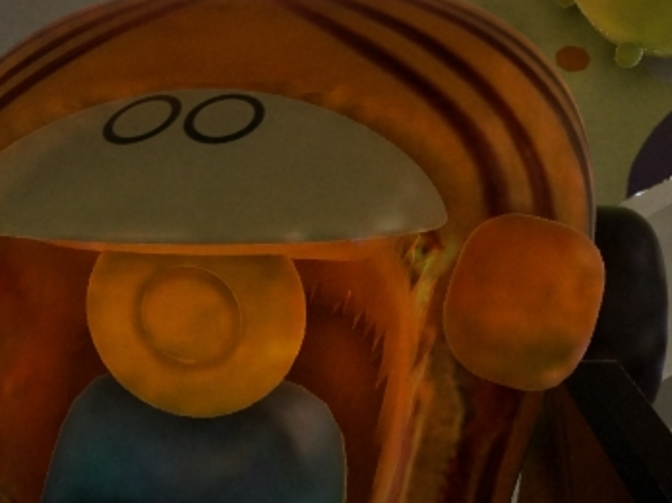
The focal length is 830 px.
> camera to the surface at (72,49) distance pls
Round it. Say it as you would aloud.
Nine centimetres
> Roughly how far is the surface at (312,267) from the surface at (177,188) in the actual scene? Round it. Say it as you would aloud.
Three centimetres
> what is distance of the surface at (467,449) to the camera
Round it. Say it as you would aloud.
Seven centimetres
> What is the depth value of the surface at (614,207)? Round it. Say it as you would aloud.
Eleven centimetres
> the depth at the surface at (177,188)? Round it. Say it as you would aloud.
Seven centimetres
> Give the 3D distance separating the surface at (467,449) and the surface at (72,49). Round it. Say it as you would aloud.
Six centimetres
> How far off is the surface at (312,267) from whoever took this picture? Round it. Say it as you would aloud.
Nine centimetres
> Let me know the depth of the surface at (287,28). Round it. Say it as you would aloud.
Nine centimetres
